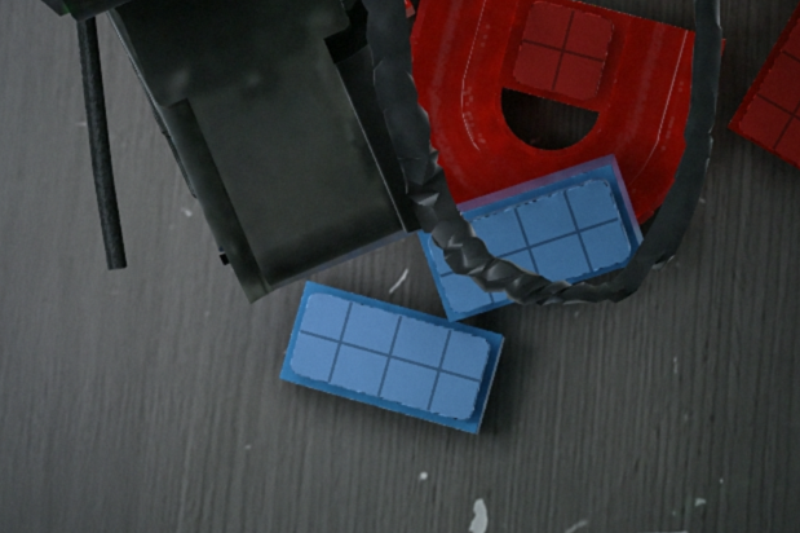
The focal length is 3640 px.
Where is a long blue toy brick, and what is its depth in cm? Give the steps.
Location: (387, 370)
Endpoints: (292, 329), (492, 385)
Size in pixels = √((492 − 292)² + (385 − 329)²) = 208 px
Actual size ≈ 6.4 cm
Distance from the camera = focal length × actual size / size in pixels = 3640 × 6.4 / 208 = 112.0 cm
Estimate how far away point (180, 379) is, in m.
1.157
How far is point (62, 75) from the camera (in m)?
1.167
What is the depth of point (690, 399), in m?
1.146
